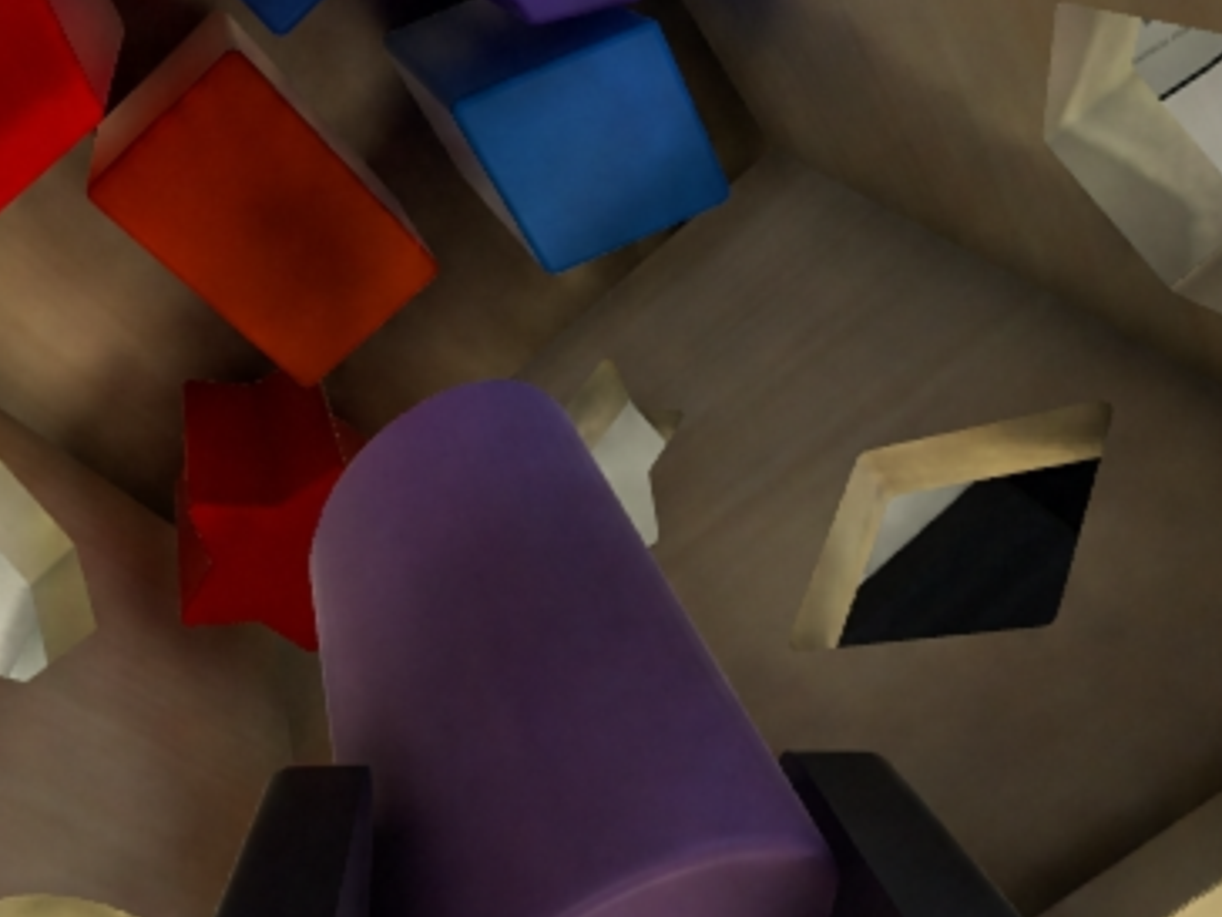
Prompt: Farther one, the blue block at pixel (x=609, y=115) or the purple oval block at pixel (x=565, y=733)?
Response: the blue block

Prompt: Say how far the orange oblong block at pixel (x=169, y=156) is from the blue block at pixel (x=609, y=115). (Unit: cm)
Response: 5.1 cm

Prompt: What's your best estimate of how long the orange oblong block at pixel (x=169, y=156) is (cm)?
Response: 4.4 cm

